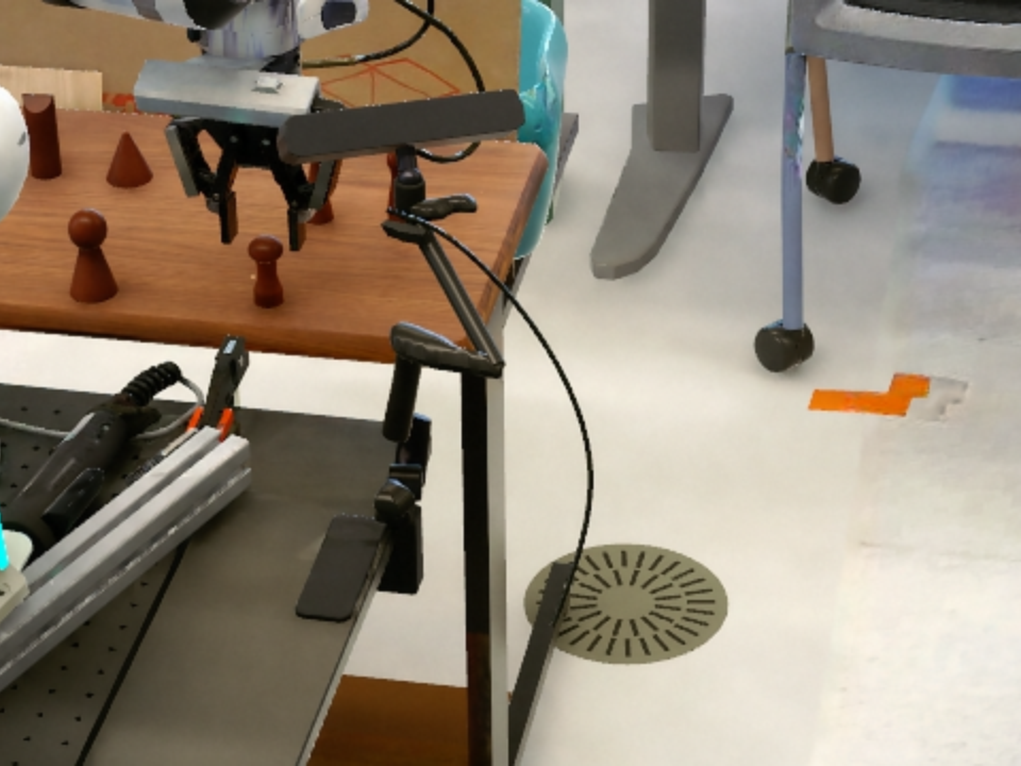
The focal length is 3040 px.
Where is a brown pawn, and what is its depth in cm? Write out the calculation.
Location: (88, 237)
Edges: (91, 208), (95, 303)
Size in the image = √((95 - 91)² + (303 - 208)²) = 95 px
Actual size ≈ 7.7 cm
Distance from the camera = focal length · actual size / size in the image = 3040 · 7.7 / 95 = 246.4 cm
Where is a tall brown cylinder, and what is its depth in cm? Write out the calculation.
Location: (47, 120)
Edges: (37, 94), (47, 178)
Size in the image = √((47 - 37)² + (178 - 94)²) = 85 px
Actual size ≈ 7.5 cm
Distance from the camera = focal length · actual size / size in the image = 3040 · 7.5 / 85 = 268.2 cm
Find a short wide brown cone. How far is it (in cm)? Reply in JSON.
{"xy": [137, 169], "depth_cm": 256.8}
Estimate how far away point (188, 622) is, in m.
2.066
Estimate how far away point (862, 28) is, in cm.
352.3
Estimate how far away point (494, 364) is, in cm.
204.7
